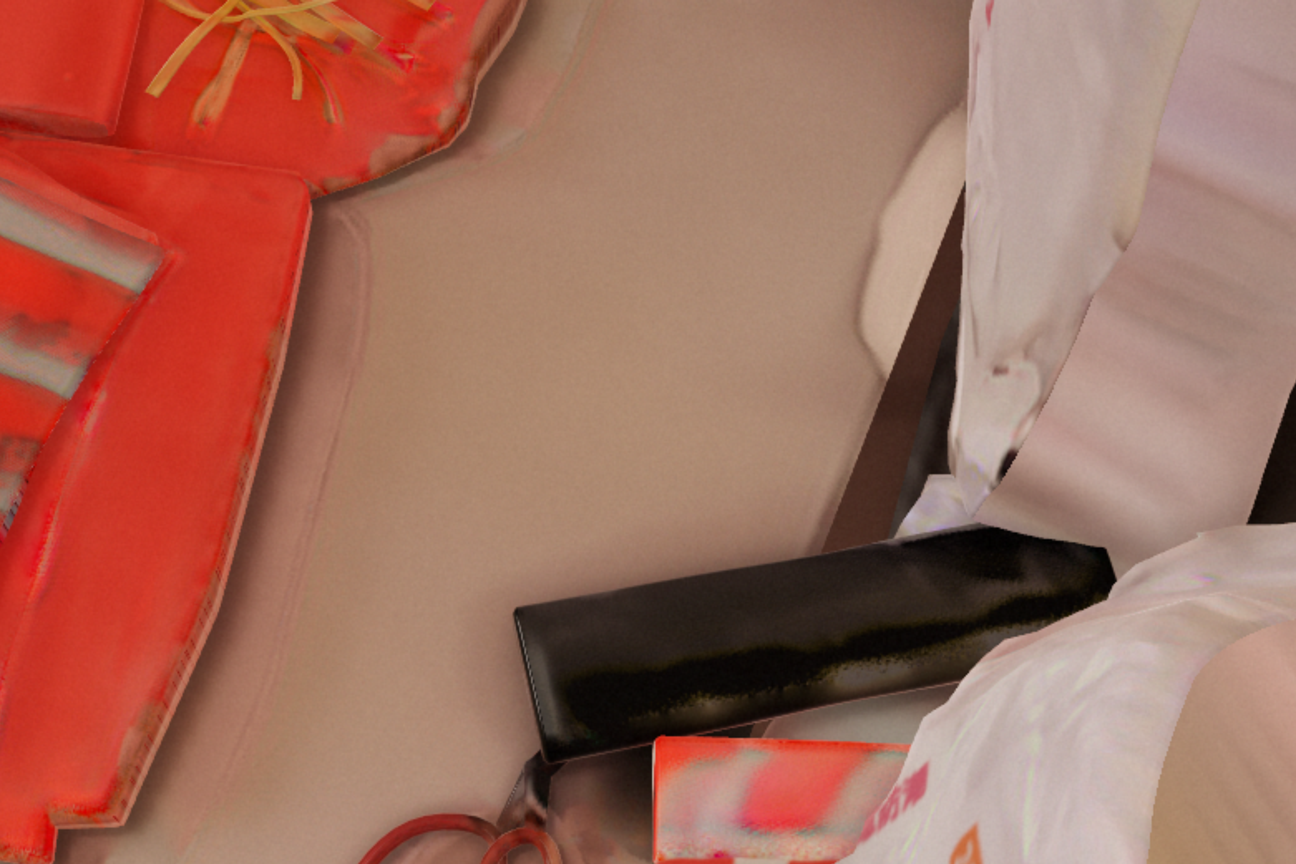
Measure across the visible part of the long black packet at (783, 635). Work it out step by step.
Physical size ≈ 32.7 cm
Edges: (526, 687), (1113, 569)
Size in the image = √((1113 - 526)² + (687 - 569)²) = 599 px
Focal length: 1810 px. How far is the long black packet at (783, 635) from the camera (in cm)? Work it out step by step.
Distance from the camera = focal length · physical size / size in the image = 1810 · 32.7 / 599 = 98.8 cm
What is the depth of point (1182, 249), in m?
0.845
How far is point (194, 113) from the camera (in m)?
1.052
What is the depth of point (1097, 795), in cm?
68.1
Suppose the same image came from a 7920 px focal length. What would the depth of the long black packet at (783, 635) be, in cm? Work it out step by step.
Distance from the camera = focal length · physical size / size in the image = 7920 · 32.7 / 599 = 432.4 cm
